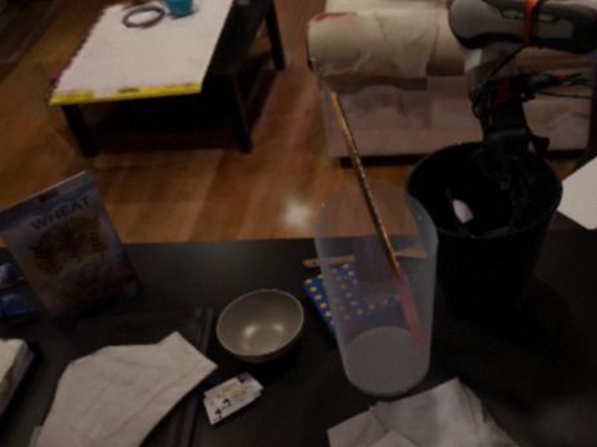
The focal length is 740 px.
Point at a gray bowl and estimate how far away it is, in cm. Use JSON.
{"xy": [253, 330], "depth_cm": 145.6}
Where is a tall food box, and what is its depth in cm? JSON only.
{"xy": [99, 277], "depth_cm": 150.6}
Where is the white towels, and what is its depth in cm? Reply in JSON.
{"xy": [433, 430], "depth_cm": 124.7}
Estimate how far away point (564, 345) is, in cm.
136.9
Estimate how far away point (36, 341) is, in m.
1.502
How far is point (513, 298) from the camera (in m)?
1.382
